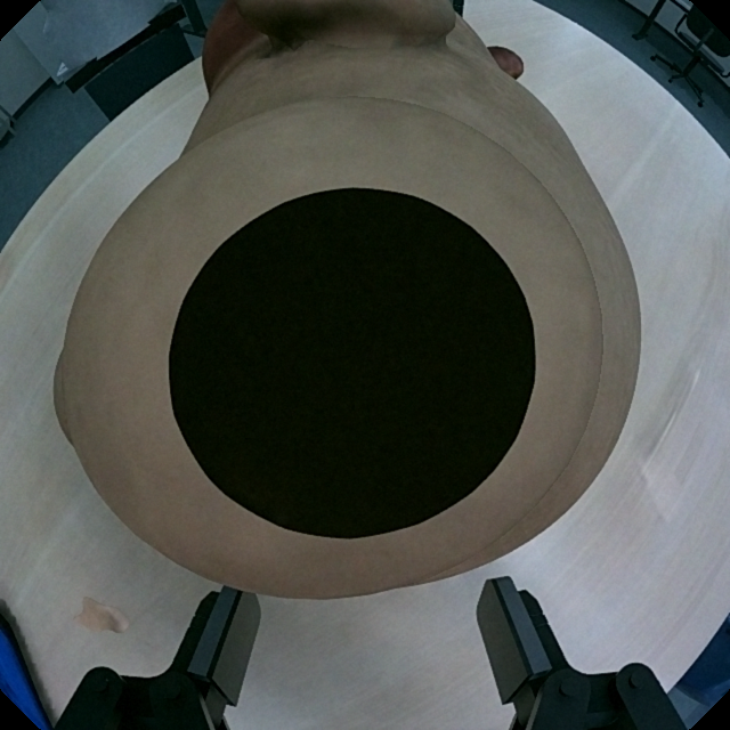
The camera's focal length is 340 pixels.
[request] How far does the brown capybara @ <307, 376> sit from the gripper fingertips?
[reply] about 0.090 m
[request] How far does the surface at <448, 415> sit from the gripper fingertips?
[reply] about 0.075 m
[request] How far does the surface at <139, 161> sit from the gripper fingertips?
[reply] about 0.276 m
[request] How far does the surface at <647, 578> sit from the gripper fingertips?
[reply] about 0.181 m
